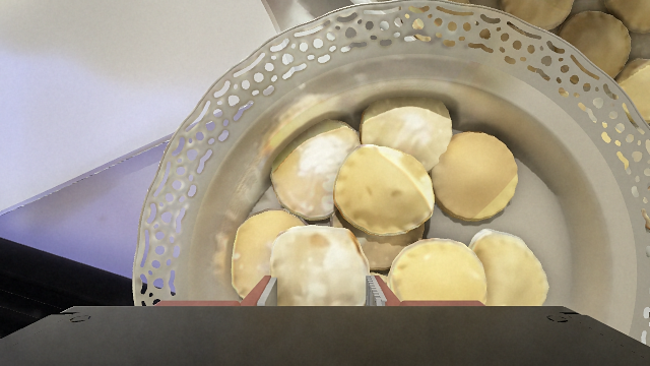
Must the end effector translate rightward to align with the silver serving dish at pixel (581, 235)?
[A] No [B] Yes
[B]

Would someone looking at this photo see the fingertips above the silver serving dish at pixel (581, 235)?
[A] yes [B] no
[B]

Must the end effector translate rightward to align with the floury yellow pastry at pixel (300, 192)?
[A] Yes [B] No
[B]

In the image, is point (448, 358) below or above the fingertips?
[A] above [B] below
[B]

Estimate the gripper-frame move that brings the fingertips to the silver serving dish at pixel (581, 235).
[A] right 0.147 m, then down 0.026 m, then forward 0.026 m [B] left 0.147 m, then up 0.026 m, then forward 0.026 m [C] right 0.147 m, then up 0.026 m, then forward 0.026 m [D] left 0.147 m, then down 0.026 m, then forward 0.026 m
[C]

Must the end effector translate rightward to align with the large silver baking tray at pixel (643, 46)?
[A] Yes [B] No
[A]

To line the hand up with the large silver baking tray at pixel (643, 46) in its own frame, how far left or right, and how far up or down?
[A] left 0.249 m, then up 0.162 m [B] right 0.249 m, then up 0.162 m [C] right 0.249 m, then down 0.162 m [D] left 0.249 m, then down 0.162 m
[B]

